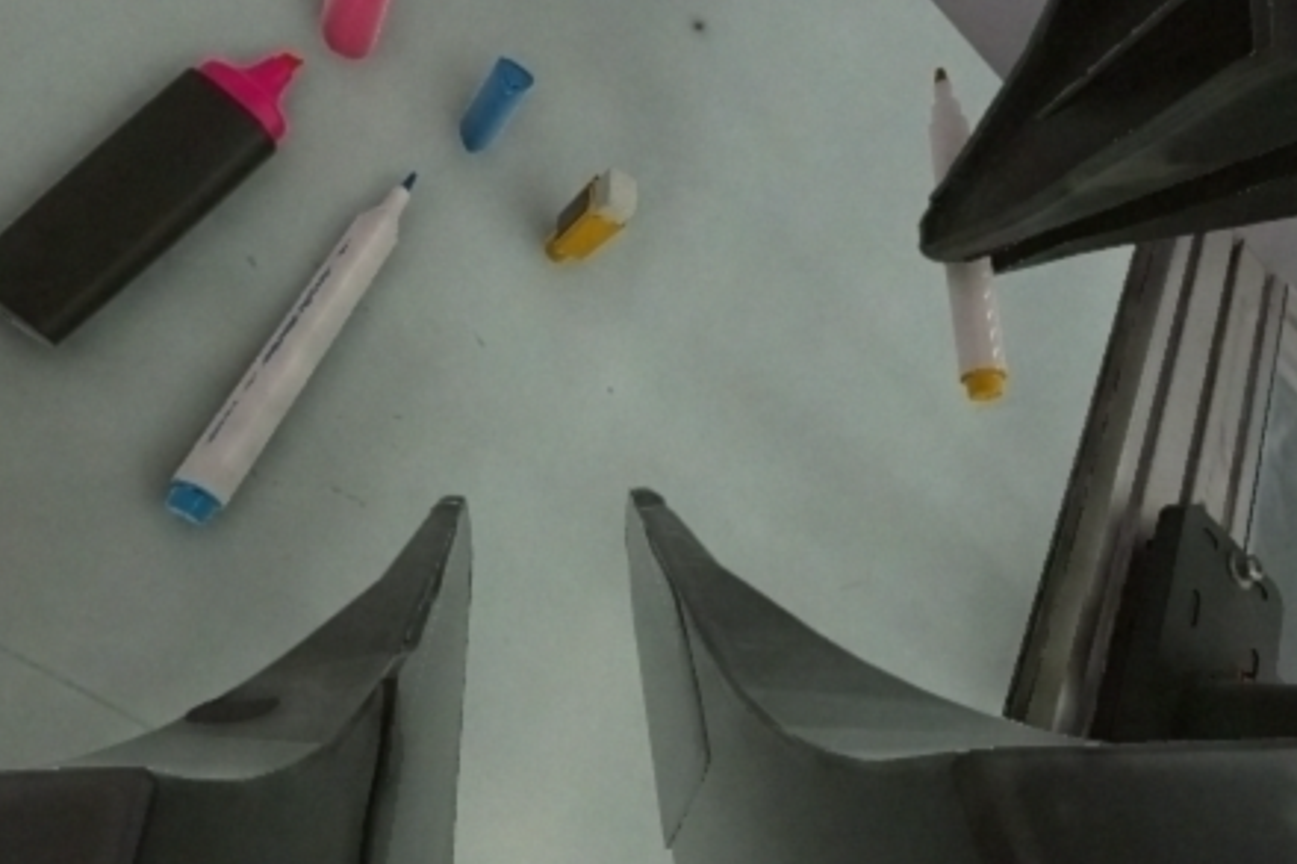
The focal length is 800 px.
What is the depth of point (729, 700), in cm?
7.5
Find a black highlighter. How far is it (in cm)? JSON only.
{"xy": [51, 240], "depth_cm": 17.7}
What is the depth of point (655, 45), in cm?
29.1
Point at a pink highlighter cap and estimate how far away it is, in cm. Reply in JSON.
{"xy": [358, 1], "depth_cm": 21.5}
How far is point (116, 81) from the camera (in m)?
0.205
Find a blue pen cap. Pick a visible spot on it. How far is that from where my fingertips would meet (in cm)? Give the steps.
Where the fingertips would meet: pixel (546, 477), depth ≈ 14.2 cm
Blue pen cap: pixel (508, 89), depth ≈ 22.1 cm
Forward = object depth − fingertip depth = 22.1 − 14.2 = 7.9 cm
Right of the fingertips ≈ -1.0 cm
Down from the fingertips ≈ -10.1 cm
Distance = √(forward² + right² + down²) = √(7.9² + (-1.0)² + (-10.1)²) = 12.9 cm
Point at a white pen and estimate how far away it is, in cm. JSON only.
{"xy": [198, 479], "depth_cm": 18.1}
